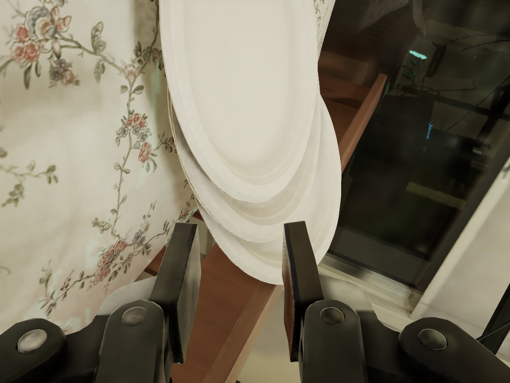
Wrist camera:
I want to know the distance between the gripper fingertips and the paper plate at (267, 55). 27.7 centimetres
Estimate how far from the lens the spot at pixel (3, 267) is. 22.1 centimetres
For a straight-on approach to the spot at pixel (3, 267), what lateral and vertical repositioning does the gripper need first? left 13.6 centimetres / down 6.4 centimetres
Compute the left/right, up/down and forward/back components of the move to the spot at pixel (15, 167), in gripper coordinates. left 12.2 centimetres / down 1.0 centimetres / forward 8.6 centimetres
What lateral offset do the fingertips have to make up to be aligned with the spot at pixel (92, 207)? left 10.7 centimetres
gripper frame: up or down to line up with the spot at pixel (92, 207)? down
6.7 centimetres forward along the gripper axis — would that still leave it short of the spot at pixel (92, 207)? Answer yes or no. yes
